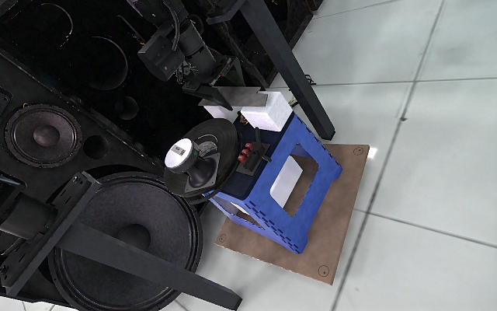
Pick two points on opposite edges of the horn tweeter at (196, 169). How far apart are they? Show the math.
True size ≈ 12.2 cm
Opposite edges: (166, 155), (216, 179)
Size in the image = √((216 − 166)² + (179 − 155)²) = 55 px
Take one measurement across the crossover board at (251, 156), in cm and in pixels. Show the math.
True size ≈ 8.0 cm
Opposite edges: (242, 173), (260, 142)
Size in the image = √((260 − 242)² + (173 − 142)²) = 36 px
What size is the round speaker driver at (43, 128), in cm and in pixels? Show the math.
True size ≈ 16.6 cm
Opposite edges: (42, 167), (44, 104)
Size in the image = √((44 − 42)² + (167 − 104)²) = 63 px
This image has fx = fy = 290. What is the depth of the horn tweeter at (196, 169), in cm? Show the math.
Distance from the camera = focal length × true size / size in the image = 290 × 12.2 / 55 = 64.3 cm
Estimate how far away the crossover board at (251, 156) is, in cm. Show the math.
Distance from the camera = focal length × true size / size in the image = 290 × 8.0 / 36 = 64.4 cm
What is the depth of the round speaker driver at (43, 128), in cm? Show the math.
Distance from the camera = focal length × true size / size in the image = 290 × 16.6 / 63 = 76.4 cm
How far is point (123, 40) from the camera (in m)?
0.874
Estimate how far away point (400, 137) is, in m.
0.893
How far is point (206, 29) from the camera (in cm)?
105.2
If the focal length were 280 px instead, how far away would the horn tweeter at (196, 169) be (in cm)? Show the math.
Distance from the camera = focal length × true size / size in the image = 280 × 12.2 / 55 = 62.1 cm
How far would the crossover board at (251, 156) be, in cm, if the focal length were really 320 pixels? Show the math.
Distance from the camera = focal length × true size / size in the image = 320 × 8.0 / 36 = 71.1 cm
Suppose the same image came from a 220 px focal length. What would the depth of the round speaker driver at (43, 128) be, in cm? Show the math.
Distance from the camera = focal length × true size / size in the image = 220 × 16.6 / 63 = 58.0 cm
